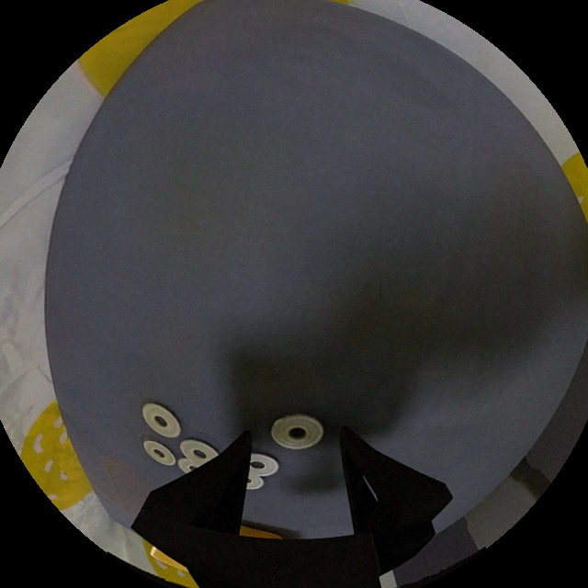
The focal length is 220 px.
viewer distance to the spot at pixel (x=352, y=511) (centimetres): 7.0
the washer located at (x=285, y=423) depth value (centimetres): 11.5
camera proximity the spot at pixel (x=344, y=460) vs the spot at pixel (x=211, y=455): spot at pixel (x=344, y=460)
